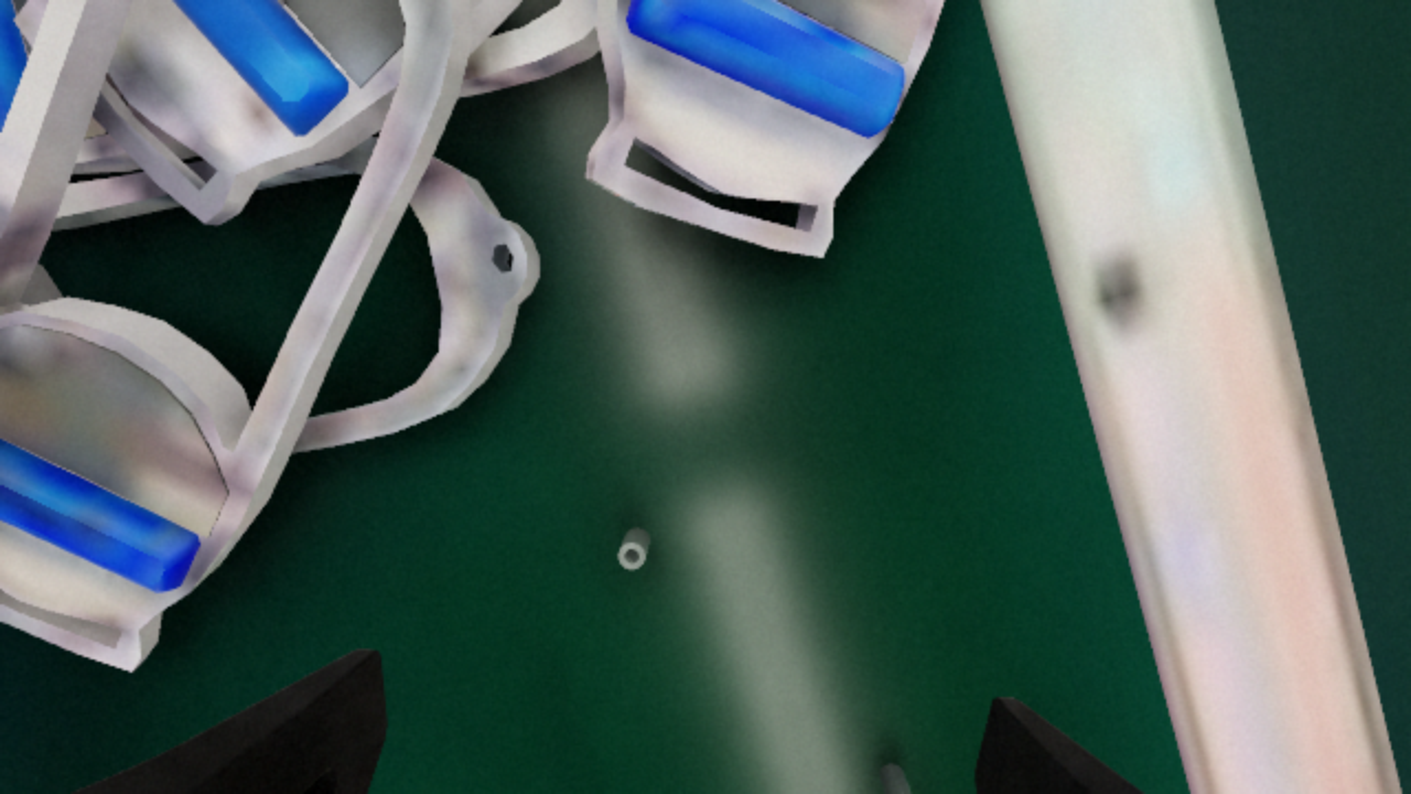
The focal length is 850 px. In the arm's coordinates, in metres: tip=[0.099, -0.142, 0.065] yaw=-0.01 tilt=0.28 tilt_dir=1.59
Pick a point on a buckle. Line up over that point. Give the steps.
Buckle: at (162, 510)
Where the gripper would land: (696, 573)
Gap right in the image ~ -0.092 m
Gap up in the image ~ 0.011 m
Image right, in the arm's axes = (cos(yaw), sin(yaw)) = (cos(-0.01), sin(-0.01)) = (1.000, -0.010)
Image up, in the arm's axes = (-sin(yaw), cos(yaw)) = (0.010, 1.000)
Move = gap right * image right + gap up * image up = -0.092 * (1.000, -0.010) + 0.011 * (0.010, 1.000) = (-0.092, 0.012) m
Target = tip + move = (0.099, -0.142) + (-0.092, 0.012) = (0.007, -0.130) m
Distance to move = sqrt((-0.092)**2 + 0.012**2) = 0.093 m
Lined up to begin with (within 0.02 m)? 0.093 >= 0.02, so no
